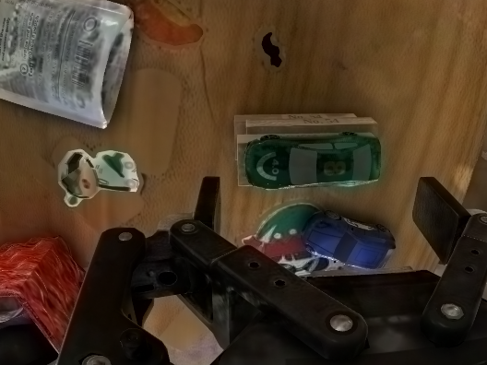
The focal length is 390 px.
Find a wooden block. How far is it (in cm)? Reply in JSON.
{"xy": [283, 126], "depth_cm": 21.2}
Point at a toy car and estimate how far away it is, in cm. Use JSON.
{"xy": [324, 156], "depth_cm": 18.3}
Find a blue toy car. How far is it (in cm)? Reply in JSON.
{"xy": [365, 248], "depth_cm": 24.7}
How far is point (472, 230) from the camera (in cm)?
10.9
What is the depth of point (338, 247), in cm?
25.0
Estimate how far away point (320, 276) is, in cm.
9.5
